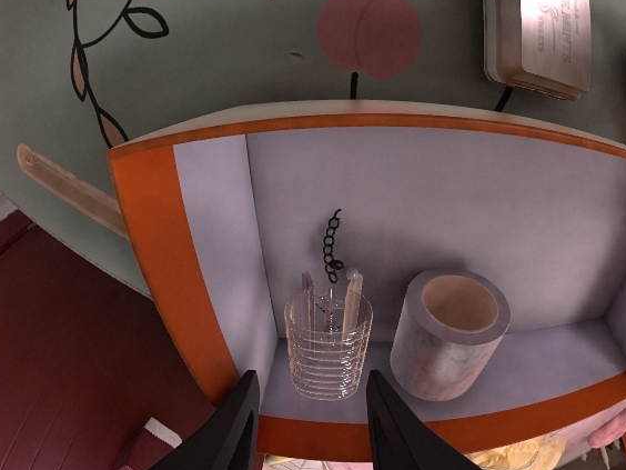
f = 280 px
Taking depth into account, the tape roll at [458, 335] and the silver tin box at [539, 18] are 10.8 centimetres apart.
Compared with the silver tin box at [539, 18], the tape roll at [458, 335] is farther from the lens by 3.9 centimetres.
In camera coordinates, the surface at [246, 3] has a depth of 7.5 centimetres.
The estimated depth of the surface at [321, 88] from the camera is 9.0 centimetres.
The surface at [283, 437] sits 10.5 centimetres from the camera.
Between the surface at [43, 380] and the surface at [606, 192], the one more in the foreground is the surface at [606, 192].
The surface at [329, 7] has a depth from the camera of 7.5 centimetres.
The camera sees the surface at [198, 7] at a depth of 7.6 centimetres.
